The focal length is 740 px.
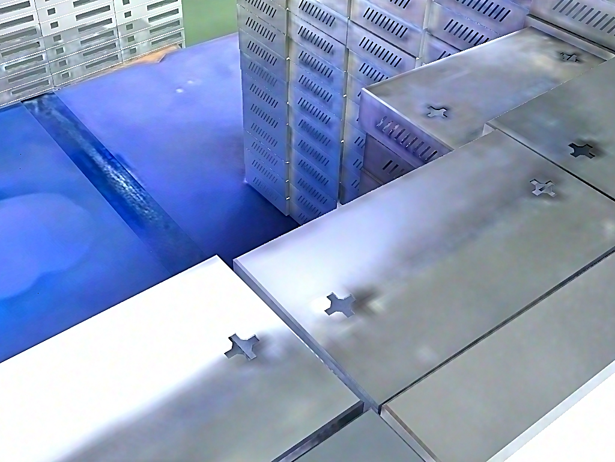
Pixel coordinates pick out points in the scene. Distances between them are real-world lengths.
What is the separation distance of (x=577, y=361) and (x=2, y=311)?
0.714 metres

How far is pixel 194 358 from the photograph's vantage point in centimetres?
26.6

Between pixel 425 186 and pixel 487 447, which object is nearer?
pixel 487 447

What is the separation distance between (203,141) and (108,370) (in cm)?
84.5

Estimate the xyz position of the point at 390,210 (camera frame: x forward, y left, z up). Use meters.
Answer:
(0.334, -0.038, 0.009)

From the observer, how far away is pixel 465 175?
0.353 metres

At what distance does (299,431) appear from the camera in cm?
24.4

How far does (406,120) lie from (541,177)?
10.4 centimetres

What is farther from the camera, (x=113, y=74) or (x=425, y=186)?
(x=113, y=74)

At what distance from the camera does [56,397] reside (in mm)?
252

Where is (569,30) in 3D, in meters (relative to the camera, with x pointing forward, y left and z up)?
(0.511, -0.181, 0.139)

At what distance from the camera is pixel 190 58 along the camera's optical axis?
125.6 centimetres

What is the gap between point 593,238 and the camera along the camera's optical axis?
322 mm

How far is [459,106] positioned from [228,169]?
24.60 inches

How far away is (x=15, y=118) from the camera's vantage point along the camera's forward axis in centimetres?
110.5

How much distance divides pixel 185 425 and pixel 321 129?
59.9 cm

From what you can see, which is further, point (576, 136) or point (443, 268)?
point (576, 136)

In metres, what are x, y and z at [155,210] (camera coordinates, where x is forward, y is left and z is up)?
(0.966, 0.199, 0.027)

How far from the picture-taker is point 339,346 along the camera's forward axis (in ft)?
0.904

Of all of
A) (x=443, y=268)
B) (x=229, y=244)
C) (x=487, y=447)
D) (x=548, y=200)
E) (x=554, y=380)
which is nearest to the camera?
(x=487, y=447)

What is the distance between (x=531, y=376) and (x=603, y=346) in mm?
34

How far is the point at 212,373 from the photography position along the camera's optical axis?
26.1cm

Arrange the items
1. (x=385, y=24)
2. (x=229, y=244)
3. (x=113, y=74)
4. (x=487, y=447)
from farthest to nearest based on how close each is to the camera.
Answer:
1. (x=113, y=74)
2. (x=229, y=244)
3. (x=385, y=24)
4. (x=487, y=447)
